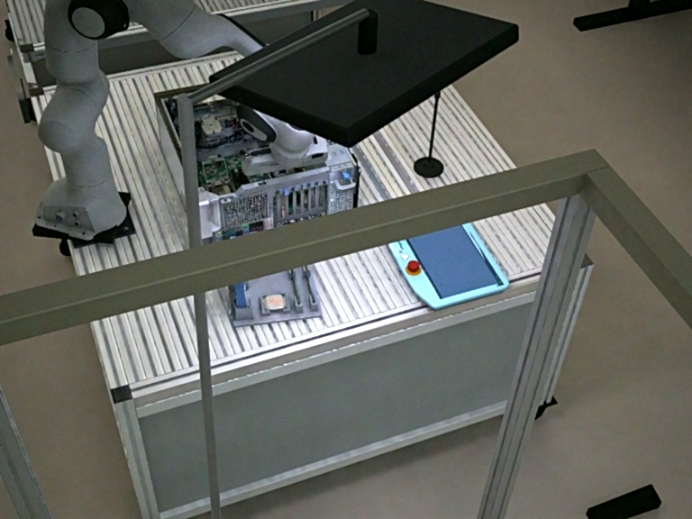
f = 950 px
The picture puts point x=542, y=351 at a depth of 1.51 m.
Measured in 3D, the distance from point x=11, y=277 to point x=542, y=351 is 2.22 m.
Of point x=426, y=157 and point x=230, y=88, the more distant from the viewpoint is point x=426, y=157.
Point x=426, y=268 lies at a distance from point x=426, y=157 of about 0.45 m.
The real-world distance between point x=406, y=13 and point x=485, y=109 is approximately 2.35 m.
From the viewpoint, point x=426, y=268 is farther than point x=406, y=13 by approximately 0.66 m.
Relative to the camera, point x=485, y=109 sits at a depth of 3.93 m.
